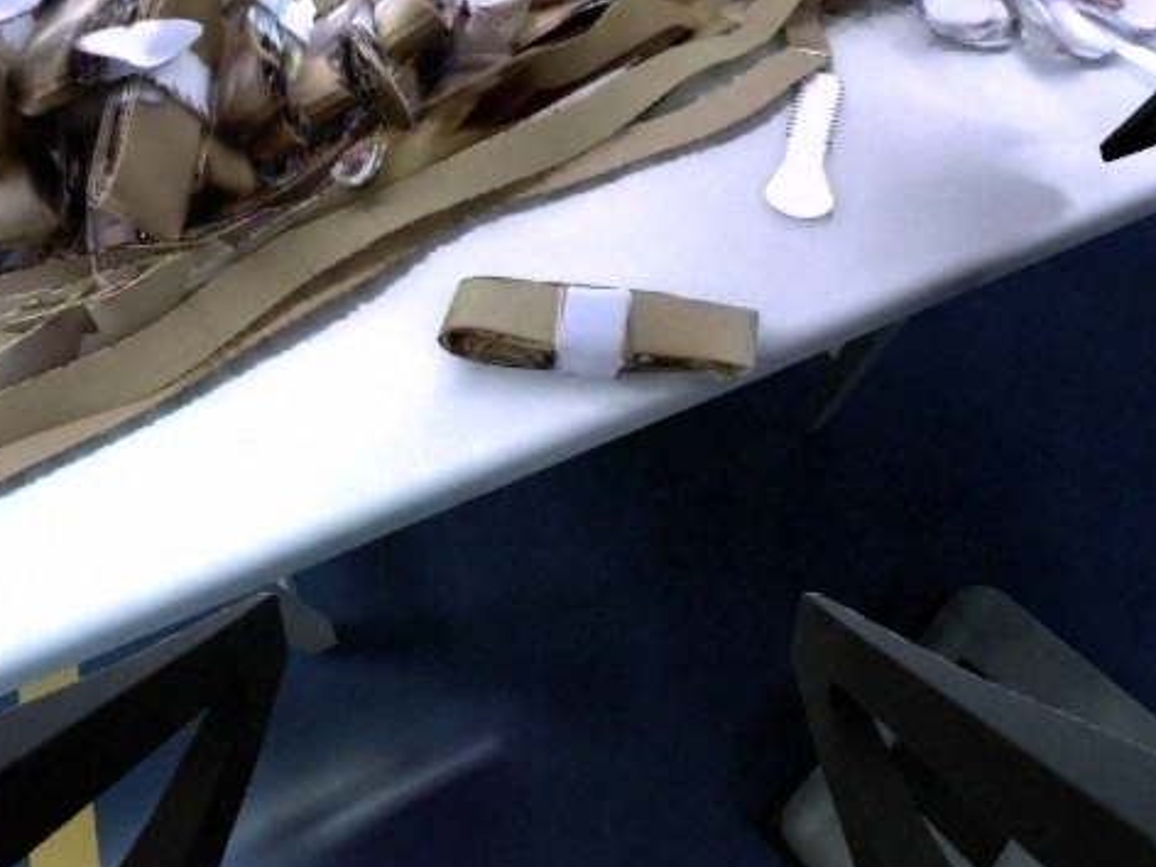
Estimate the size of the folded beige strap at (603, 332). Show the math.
True size ≈ 19.0 cm
Opposite edges: (443, 318), (756, 346)
Apparent size = sqrt((756 - 443)^2 + (346 - 318)^2) = 314 px
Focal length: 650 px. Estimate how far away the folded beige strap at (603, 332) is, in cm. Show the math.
Distance = focal length * true size / apparent size = 650 * 19.0 / 314 = 39.3 cm
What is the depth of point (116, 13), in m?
0.387
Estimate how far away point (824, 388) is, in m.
1.170
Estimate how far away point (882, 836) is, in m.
0.088
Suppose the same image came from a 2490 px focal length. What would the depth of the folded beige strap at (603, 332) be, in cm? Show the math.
Distance = focal length * true size / apparent size = 2490 * 19.0 / 314 = 150.7 cm
